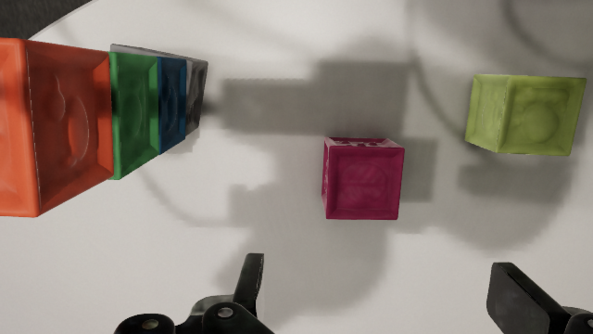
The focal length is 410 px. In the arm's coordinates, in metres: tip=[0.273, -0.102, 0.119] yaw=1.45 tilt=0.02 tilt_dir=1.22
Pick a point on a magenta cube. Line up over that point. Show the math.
Magenta cube: at (349, 181)
Going straight down, the gripper lands at: (336, 179)
Gap right in the image ≈ 0.009 m
Gap up in the image ≈ -0.002 m
Image right, in the arm's axes = (cos(yaw), sin(yaw)) = (cos(1.45), sin(1.45)) = (0.121, 0.993)
Image up, in the arm's axes = (-sin(yaw), cos(yaw)) = (-0.993, 0.121)
Move = gap right · image right + gap up · image up = 0.009 · (0.121, 0.993) + (-0.002) · (-0.993, 0.121) = (0.003, 0.009) m
Target = tip + move = (0.273, -0.102) + (0.003, 0.009) = (0.276, -0.093) m
Distance to move = √(0.003² + 0.009²) = 0.009 m
Lined up to begin with (within 0.02 m)? 0.009 < 0.02, so yes
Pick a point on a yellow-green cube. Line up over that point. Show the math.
Yellow-green cube: at (511, 118)
Going straight down, the gripper lands at: (336, 179)
Gap right in the image ≈ 0.120 m
Gap up in the image ≈ 0.046 m
Image right, in the arm's axes = (cos(yaw), sin(yaw)) = (cos(1.45), sin(1.45)) = (0.121, 0.993)
Image up, in the arm's axes = (-sin(yaw), cos(yaw)) = (-0.993, 0.121)
Move = gap right · image right + gap up · image up = 0.120 · (0.121, 0.993) + 0.046 · (-0.993, 0.121) = (-0.031, 0.125) m
Target = tip + move = (0.273, -0.102) + (-0.031, 0.125) = (0.242, 0.023) m
Distance to move = √((-0.031)² + 0.125²) = 0.129 m
Lined up to begin with (within 0.02 m)? 0.129 ≥ 0.02, so no
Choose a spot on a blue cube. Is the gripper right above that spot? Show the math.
Blue cube: at (170, 104)
Going straight down, the gripper lands at: (336, 179)
Gap right in the image ≈ -0.106 m
Gap up in the image ≈ 0.054 m
Image right, in the arm's axes = (cos(yaw), sin(yaw)) = (cos(1.45), sin(1.45)) = (0.121, 0.993)
Image up, in the arm's axes = (-sin(yaw), cos(yaw)) = (-0.993, 0.121)
Move = gap right · image right + gap up · image up = -0.106 · (0.121, 0.993) + 0.054 · (-0.993, 0.121) = (-0.066, -0.099) m
Target = tip + move = (0.273, -0.102) + (-0.066, -0.099) = (0.207, -0.201) m
Distance to move = √((-0.066)² + (-0.099)²) = 0.119 m
Lined up (within 0.02 m)? 0.119 ≥ 0.02, so no
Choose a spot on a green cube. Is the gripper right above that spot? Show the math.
Green cube: at (137, 101)
Going straight down, the gripper lands at: (336, 179)
Gap right in the image ≈ -0.108 m
Gap up in the image ≈ 0.059 m
Image right, in the arm's axes = (cos(yaw), sin(yaw)) = (cos(1.45), sin(1.45)) = (0.121, 0.993)
Image up, in the arm's axes = (-sin(yaw), cos(yaw)) = (-0.993, 0.121)
Move = gap right · image right + gap up · image up = -0.108 · (0.121, 0.993) + 0.059 · (-0.993, 0.121) = (-0.072, -0.100) m
Target = tip + move = (0.273, -0.102) + (-0.072, -0.100) = (0.201, -0.202) m
Distance to move = √((-0.072)² + (-0.100)²) = 0.123 m
Lined up (within 0.02 m)? 0.123 ≥ 0.02, so no
